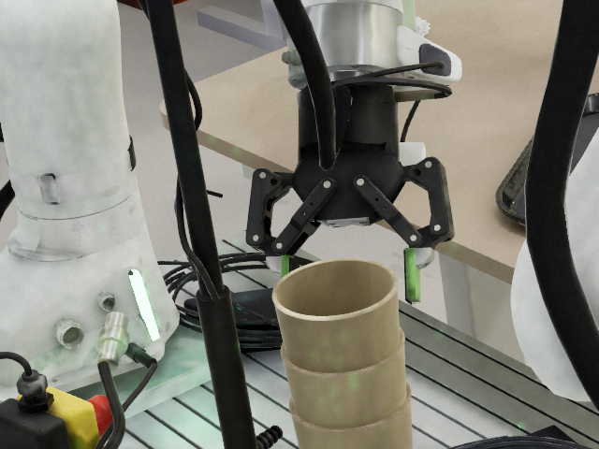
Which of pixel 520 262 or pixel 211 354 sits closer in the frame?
pixel 520 262

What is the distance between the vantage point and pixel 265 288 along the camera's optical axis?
182.1 centimetres

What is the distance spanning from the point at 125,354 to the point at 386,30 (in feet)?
1.47

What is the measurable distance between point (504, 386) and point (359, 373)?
38.2 centimetres

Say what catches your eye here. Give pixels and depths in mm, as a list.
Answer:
- beige cup (341, 307): 1382 mm

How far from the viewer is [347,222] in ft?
4.60

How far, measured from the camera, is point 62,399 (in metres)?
1.57

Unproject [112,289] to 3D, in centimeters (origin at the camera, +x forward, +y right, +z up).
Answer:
(169.6, -16.6, -5.8)

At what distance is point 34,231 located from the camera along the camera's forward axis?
5.557 feet

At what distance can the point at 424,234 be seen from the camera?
1.38 meters

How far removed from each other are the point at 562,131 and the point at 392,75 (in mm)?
494

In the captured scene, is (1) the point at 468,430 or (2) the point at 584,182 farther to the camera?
(1) the point at 468,430

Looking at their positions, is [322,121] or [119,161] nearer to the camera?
[322,121]

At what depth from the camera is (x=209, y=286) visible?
128.5 cm

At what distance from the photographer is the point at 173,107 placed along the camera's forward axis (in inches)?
48.37

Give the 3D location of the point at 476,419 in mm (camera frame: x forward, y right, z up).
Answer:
(1624, 151, -166)

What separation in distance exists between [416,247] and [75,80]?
352 millimetres

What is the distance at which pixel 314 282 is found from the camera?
1372 mm
